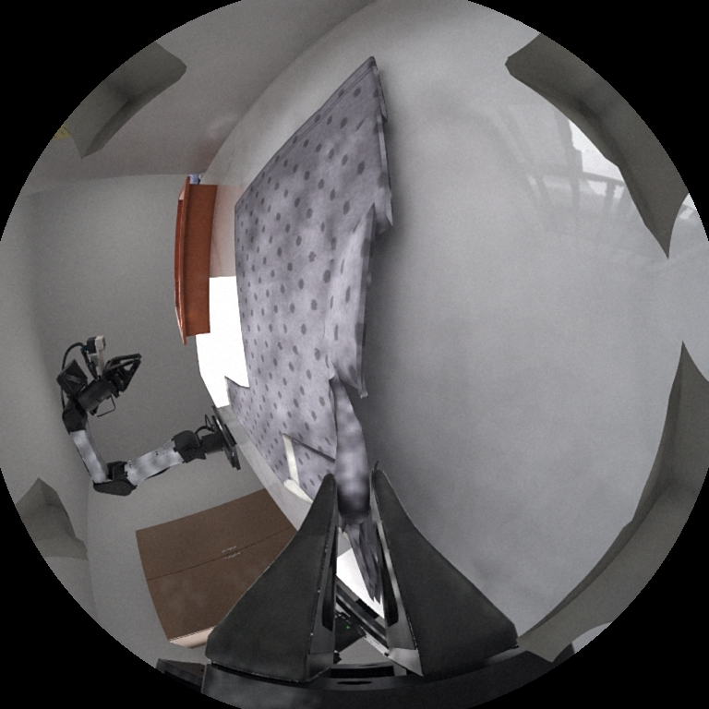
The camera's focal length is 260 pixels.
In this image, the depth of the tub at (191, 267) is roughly 46.0 cm.
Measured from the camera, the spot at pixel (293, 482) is 29.5 cm away.
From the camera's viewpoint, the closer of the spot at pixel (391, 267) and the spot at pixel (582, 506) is the spot at pixel (582, 506).
